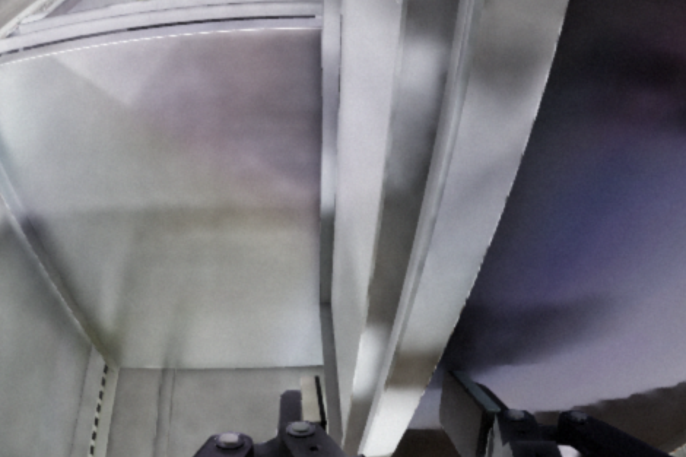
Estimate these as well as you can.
**Question:** Quick sanity check: is the spot at (599, 370) closer than 6 cm to the end effector tips? Answer in JSON.
**Answer:** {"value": false}

**Question:** Quick sanity check: is the spot at (264, 175) closer than 90 cm to the end effector tips? Answer in JSON.
**Answer:** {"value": true}

**Question:** Quick sanity check: is the spot at (577, 373) closer than 4 cm to the end effector tips? Answer in JSON.
**Answer:** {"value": false}

